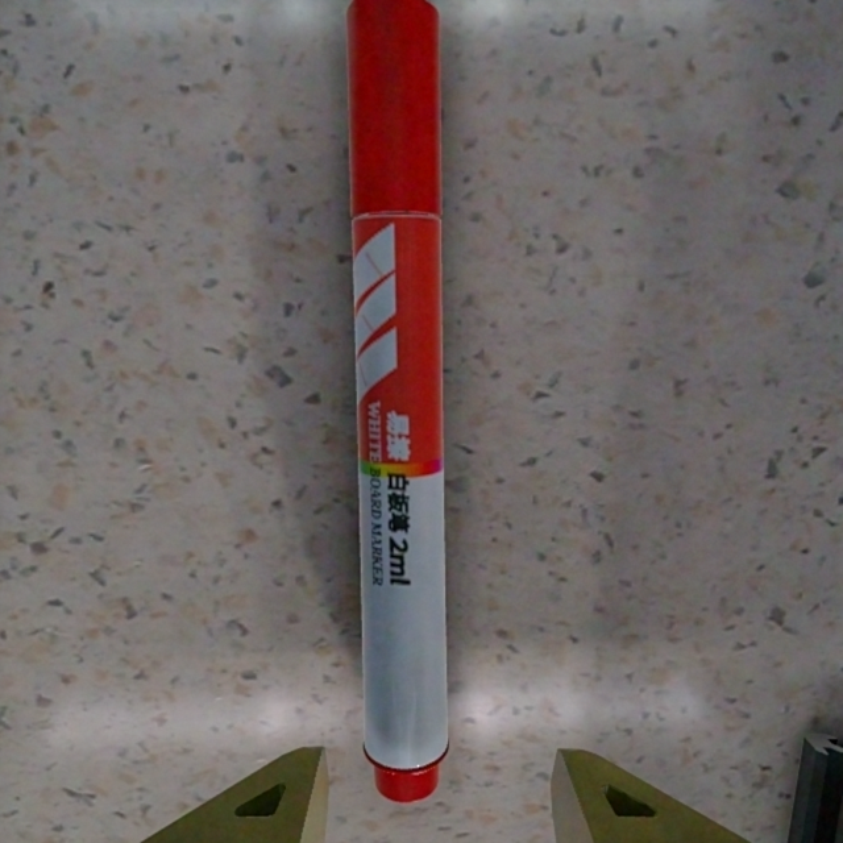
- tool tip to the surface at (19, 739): 9 centimeters
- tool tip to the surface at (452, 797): 5 centimeters
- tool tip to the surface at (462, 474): 5 centimeters
